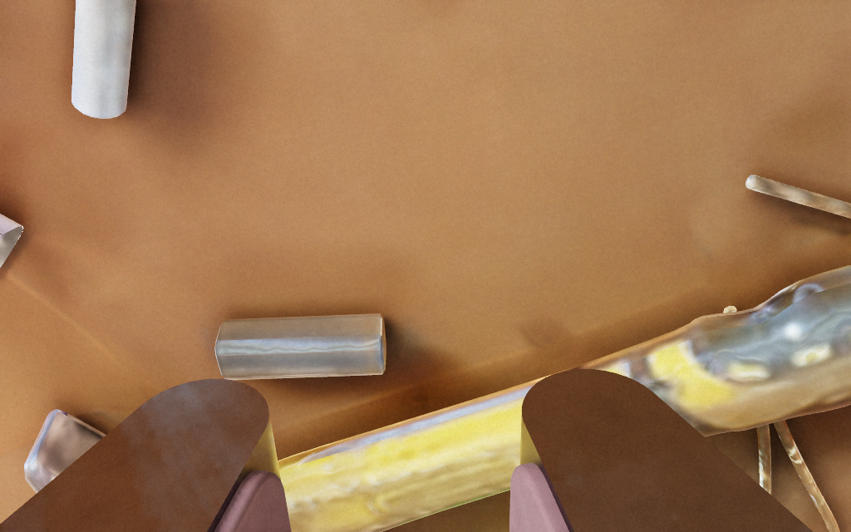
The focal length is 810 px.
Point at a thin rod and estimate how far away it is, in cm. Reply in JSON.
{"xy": [755, 184], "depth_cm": 17.9}
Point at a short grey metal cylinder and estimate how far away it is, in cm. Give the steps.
Position in the image: (234, 349)
Opposite edges: (215, 350), (386, 343)
Span in pixels = sqrt((386 - 215)**2 + (350 - 343)**2) = 171 px
Actual span ~ 4.2 cm
Distance = focal length * actual span / span in pixels = 810 * 4.2 / 171 = 19.9 cm
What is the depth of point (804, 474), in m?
0.242
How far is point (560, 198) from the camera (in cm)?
18.5
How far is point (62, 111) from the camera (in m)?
0.171
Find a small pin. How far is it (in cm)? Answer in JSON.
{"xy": [99, 34], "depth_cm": 15.0}
